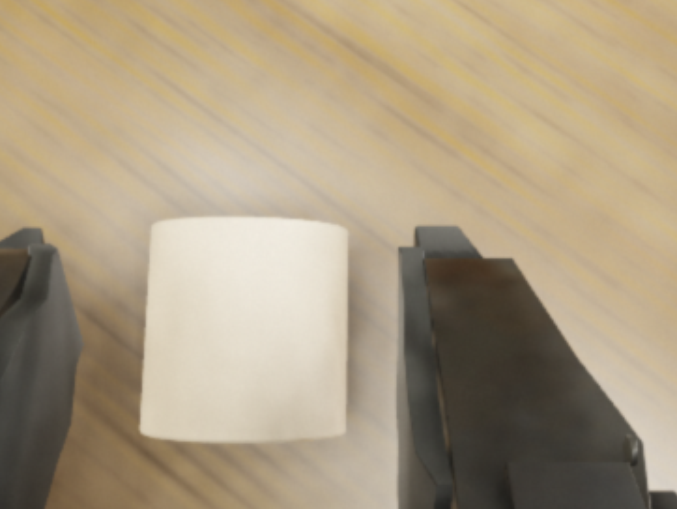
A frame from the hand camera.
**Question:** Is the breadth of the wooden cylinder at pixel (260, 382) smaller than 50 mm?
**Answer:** Yes

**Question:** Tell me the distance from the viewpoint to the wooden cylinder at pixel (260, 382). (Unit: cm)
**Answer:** Approximately 12.0 cm

